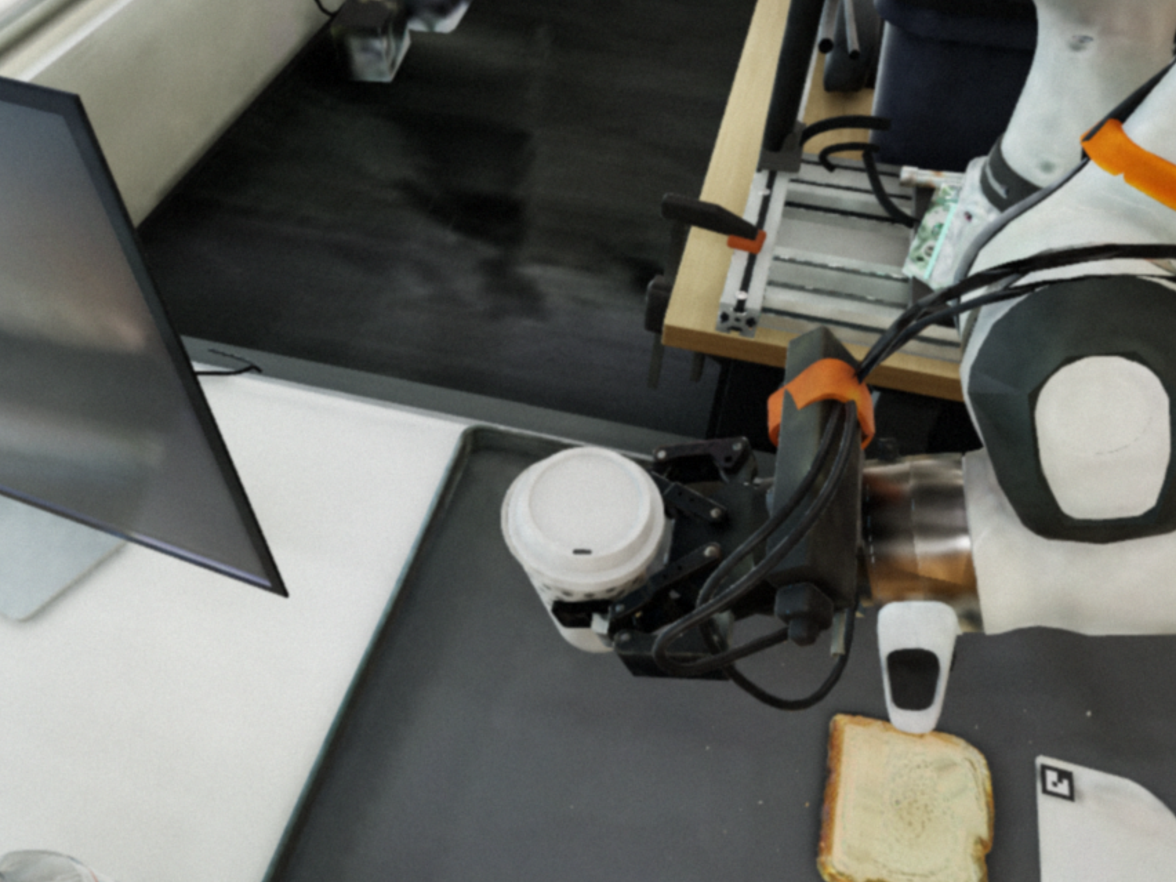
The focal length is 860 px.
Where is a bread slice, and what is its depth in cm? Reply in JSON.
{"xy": [900, 839], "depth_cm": 52.2}
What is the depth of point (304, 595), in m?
0.64
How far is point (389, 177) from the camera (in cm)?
226.0
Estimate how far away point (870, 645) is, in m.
0.61
